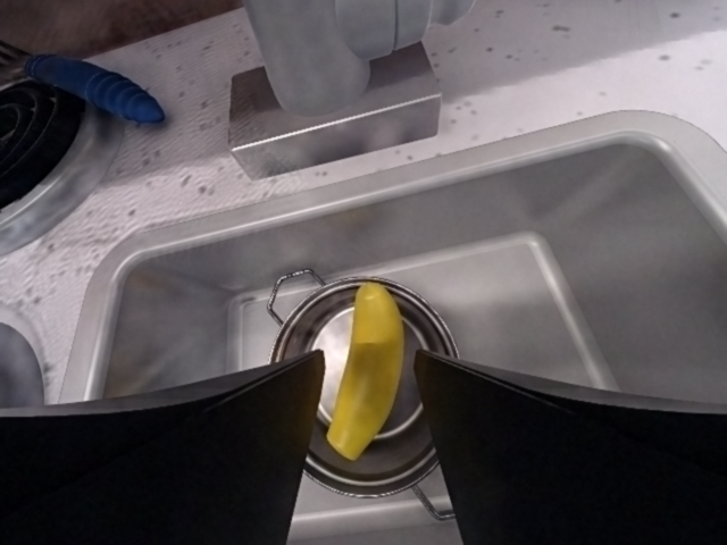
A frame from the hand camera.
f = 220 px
Please compare point (272, 189) and point (399, 394) and say which is nearer to the camera.

point (272, 189)

distance camera point (13, 285)
Report lengths in metres.

0.112 m

Let me know the depth of point (506, 58). Report lengths in metres.

0.109 m

Of point (336, 307) and the yellow banana seen at (357, 422), which sits deeper in the scene?

point (336, 307)

I'd like the distance from the camera to point (620, 24). Report lengths in metres.

0.104 m

distance point (620, 24) and the yellow banana seen at (357, 422)
Report lengths in metres.

0.226 m

what depth is point (139, 105) at
Report lengths in metres.

0.122 m

